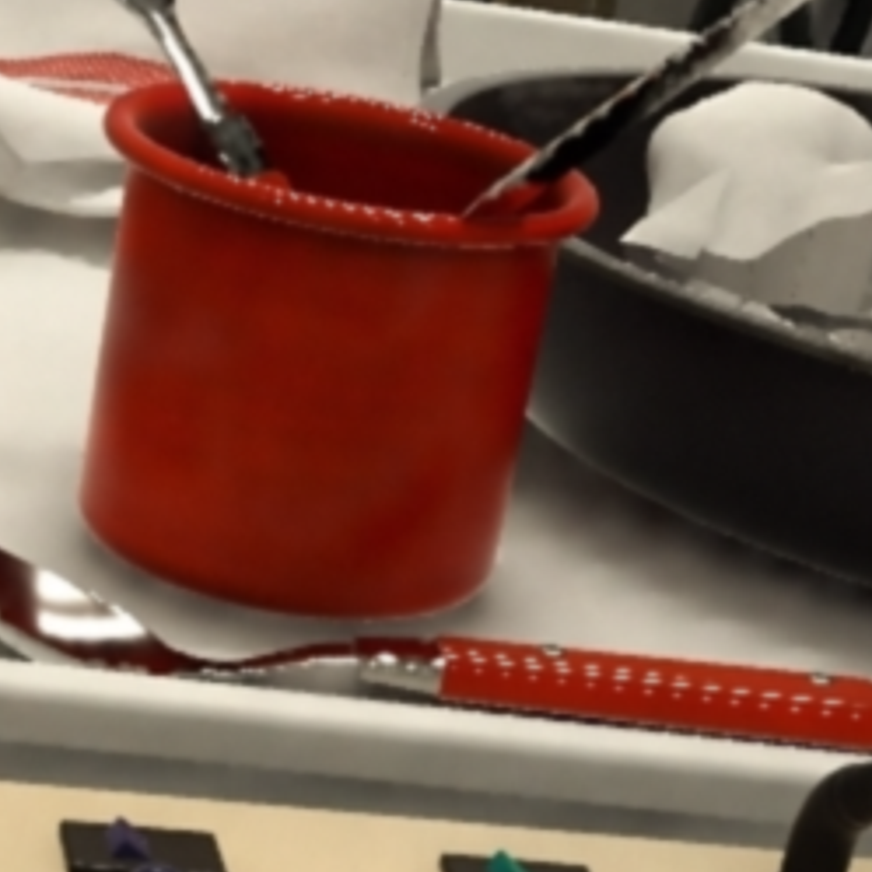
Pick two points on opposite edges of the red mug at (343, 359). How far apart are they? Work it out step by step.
True span ~ 7.9 cm
Edge pixels: (105, 312), (528, 397)
Span in the image = sqrt((528 - 105)**2 + (397 - 312)**2) = 431 px
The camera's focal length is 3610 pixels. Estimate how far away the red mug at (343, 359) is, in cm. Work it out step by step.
Distance from the camera = focal length * true span / span in the image = 3610 * 7.9 / 431 = 66.2 cm
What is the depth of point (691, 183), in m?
0.85
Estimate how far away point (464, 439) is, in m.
0.65
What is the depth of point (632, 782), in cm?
55.4
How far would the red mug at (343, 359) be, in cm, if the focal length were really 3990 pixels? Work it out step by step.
Distance from the camera = focal length * true span / span in the image = 3990 * 7.9 / 431 = 73.1 cm
